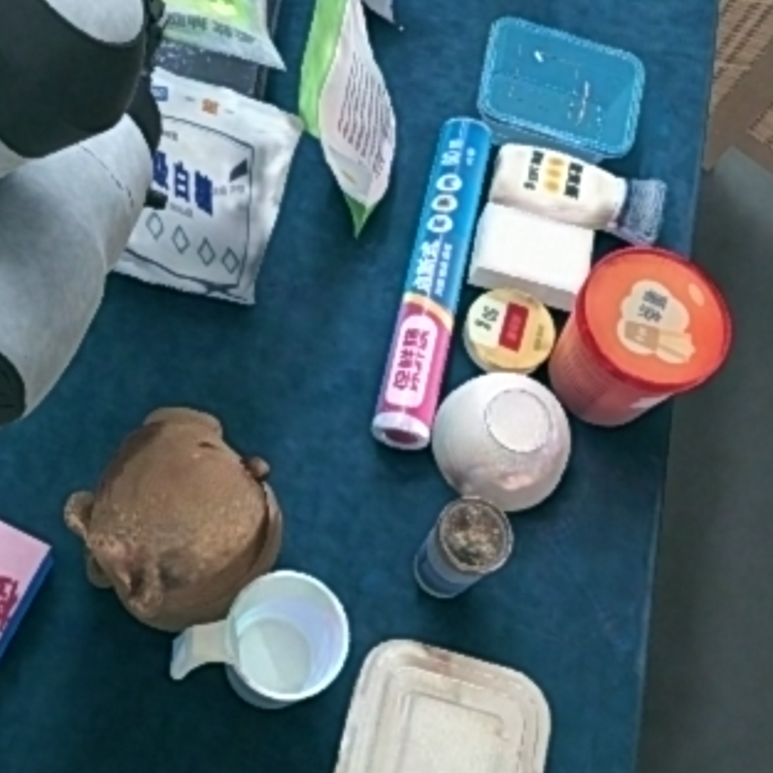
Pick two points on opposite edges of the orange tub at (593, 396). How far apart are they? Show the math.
Actual size ≈ 8.2 cm
Edges: (555, 345), (636, 416)
Size in the image = sqrt((636 - 555)^2 + (416 - 345)^2) = 108 px
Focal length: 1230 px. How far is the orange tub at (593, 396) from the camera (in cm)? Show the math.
Distance = focal length * actual size / size in the image = 1230 * 8.2 / 108 = 93.4 cm
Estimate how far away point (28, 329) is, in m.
0.476
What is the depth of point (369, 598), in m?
0.901
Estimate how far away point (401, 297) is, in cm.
102.2
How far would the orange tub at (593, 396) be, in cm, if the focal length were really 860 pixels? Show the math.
Distance = focal length * actual size / size in the image = 860 * 8.2 / 108 = 65.3 cm
